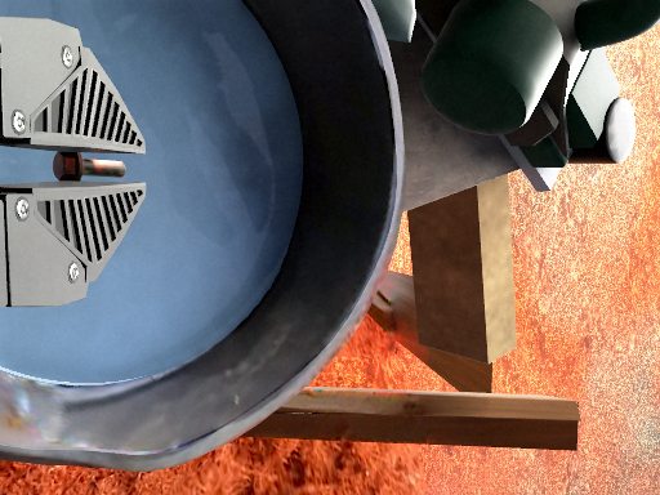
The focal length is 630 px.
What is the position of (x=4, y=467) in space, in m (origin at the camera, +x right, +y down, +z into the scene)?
(-0.423, 0.285, 0.813)

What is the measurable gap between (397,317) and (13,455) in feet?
3.035

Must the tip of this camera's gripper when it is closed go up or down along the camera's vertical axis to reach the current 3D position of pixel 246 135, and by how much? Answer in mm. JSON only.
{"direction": "up", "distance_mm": 30}

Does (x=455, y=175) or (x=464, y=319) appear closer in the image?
(x=455, y=175)

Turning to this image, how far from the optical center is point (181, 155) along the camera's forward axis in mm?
291

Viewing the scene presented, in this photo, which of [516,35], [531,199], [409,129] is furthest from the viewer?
[531,199]

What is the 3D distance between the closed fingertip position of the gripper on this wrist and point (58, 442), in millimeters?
103

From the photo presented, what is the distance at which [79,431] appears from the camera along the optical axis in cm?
24.0

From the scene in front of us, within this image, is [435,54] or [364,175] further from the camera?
[435,54]

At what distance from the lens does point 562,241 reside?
6.545 feet

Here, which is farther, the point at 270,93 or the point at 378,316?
the point at 378,316

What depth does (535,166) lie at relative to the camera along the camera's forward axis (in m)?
0.517

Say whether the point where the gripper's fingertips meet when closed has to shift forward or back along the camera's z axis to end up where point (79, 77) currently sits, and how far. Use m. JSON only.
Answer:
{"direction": "back", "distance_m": 0.044}

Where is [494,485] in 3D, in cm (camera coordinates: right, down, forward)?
(44.4, 64.2, 169.0)

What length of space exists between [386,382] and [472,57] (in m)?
1.012

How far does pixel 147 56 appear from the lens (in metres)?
0.276

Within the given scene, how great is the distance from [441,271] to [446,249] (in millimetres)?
25

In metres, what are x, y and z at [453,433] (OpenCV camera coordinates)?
(0.163, 0.246, 0.827)

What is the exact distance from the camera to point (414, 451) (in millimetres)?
1282

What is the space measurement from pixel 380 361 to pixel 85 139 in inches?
46.62

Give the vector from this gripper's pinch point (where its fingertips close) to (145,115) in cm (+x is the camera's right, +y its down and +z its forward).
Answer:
(-0.9, -3.3, 7.6)

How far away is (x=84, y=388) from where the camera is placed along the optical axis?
0.882 ft

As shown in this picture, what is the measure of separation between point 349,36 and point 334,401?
2.102ft

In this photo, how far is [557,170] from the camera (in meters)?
0.553

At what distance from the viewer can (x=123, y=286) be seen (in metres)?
0.280

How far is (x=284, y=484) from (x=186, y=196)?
0.907m

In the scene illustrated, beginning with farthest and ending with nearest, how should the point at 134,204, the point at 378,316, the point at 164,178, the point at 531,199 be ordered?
the point at 531,199
the point at 378,316
the point at 164,178
the point at 134,204
